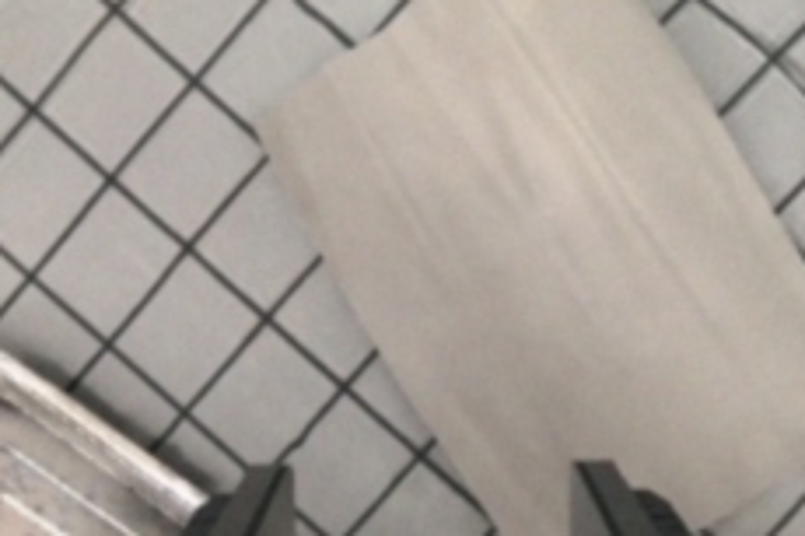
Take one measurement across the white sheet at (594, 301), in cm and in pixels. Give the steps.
Real size ~ 21.5 cm
Edges: (401, 11), (733, 511)
Size in pixels = sqrt((733 - 401)**2 + (511 - 11)**2) = 600 px
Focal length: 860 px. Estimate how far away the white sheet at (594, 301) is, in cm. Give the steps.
Depth = focal length * real size / size in pixels = 860 * 21.5 / 600 = 30.8 cm
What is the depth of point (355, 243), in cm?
31.4
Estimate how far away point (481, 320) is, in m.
0.31
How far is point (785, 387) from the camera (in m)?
0.31
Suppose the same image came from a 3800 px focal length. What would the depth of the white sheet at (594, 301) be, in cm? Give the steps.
Depth = focal length * real size / size in pixels = 3800 * 21.5 / 600 = 136.2 cm
